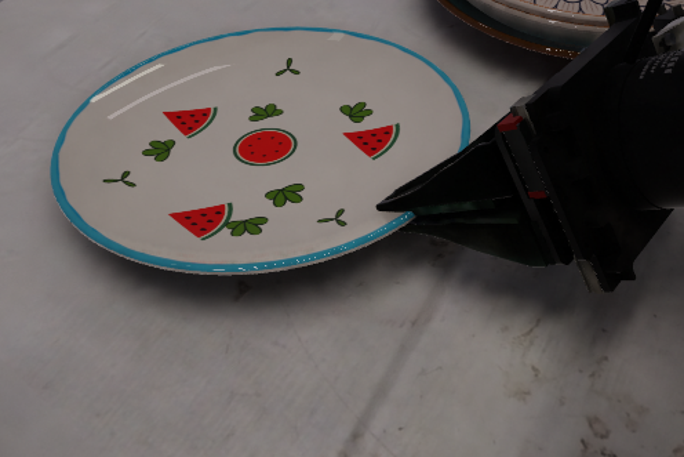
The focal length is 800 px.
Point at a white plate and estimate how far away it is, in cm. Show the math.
Position in the image: (279, 131)
Edges: (51, 180), (469, 120)
Span in pixels = sqrt((469 - 51)^2 + (180 - 120)^2) = 422 px
True span ≈ 20.4 cm
Distance = focal length * true span / span in pixels = 800 * 20.4 / 422 = 38.7 cm
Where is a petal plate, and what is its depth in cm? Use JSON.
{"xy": [505, 11], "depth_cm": 44.3}
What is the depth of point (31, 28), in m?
0.51
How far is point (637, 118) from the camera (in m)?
0.28
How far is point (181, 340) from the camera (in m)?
0.34
